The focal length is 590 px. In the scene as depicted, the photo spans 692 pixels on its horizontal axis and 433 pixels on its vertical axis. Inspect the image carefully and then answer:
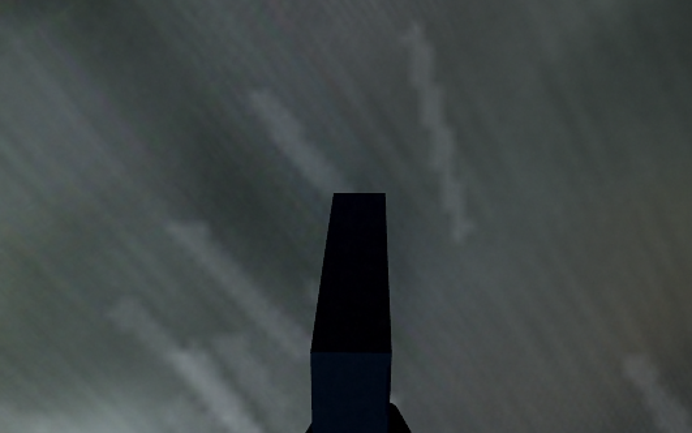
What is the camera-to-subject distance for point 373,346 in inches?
3.05

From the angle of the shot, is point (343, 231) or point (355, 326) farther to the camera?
point (343, 231)

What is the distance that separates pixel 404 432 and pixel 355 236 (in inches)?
1.32

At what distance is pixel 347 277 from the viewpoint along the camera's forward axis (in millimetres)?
93

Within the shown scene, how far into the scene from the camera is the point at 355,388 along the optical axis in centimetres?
7.9

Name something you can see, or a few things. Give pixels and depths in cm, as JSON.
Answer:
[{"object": "small dark box", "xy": [344, 342], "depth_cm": 7.8}]

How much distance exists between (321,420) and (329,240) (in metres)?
0.03

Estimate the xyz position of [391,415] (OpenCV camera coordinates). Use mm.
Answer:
(8, 34, 100)

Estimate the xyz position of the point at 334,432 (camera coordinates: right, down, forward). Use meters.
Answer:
(-0.002, 0.030, 0.081)

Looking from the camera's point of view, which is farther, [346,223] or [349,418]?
[346,223]

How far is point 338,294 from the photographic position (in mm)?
88

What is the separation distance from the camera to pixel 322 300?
0.285ft

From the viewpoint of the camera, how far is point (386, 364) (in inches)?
3.03

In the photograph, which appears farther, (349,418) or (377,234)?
(377,234)

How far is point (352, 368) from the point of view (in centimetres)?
7.7

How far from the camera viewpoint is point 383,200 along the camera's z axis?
11.9 centimetres
